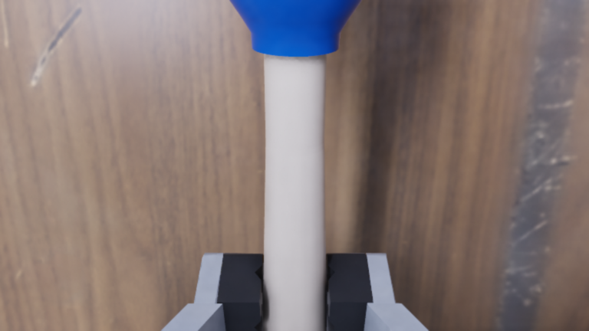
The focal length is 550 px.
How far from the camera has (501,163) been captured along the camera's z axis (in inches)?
9.23

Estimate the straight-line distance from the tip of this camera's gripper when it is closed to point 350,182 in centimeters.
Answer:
10.1

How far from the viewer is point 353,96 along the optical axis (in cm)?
22.5

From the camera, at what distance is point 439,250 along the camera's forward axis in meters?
0.248

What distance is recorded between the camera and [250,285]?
0.125m

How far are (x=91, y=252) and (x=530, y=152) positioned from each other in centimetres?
19.7

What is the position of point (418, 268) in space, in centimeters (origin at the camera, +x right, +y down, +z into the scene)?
(5.7, 4.7, 25.1)

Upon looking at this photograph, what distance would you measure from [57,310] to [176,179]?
0.294 ft

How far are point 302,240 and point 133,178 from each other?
0.139m

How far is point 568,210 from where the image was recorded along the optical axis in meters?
0.242

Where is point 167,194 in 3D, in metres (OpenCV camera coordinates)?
(-0.055, 0.013, 0.239)

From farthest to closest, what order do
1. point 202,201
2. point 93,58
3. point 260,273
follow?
point 202,201, point 93,58, point 260,273

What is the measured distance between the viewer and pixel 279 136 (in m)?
0.109

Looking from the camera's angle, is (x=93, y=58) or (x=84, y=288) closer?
(x=93, y=58)

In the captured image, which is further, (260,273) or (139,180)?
(139,180)

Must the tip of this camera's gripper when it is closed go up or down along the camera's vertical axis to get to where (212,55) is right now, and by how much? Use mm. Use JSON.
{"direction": "up", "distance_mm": 70}

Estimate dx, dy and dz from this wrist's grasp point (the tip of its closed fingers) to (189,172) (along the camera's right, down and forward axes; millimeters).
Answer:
(-45, -23, 95)

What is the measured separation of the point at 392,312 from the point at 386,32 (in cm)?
13.0

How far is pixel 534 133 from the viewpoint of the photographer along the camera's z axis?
230mm

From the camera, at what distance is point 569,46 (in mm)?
218

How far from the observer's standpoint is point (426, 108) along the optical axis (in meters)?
0.227

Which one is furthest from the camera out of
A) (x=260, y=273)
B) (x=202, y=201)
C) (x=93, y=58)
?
(x=202, y=201)

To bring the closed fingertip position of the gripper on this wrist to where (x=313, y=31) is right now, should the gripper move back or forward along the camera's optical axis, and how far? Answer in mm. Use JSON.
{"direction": "back", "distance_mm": 44}

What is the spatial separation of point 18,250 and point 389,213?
0.167m

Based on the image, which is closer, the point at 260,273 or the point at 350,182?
the point at 260,273

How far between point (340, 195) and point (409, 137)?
0.038 metres

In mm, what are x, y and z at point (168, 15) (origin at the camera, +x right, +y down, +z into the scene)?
(-49, -58, 214)
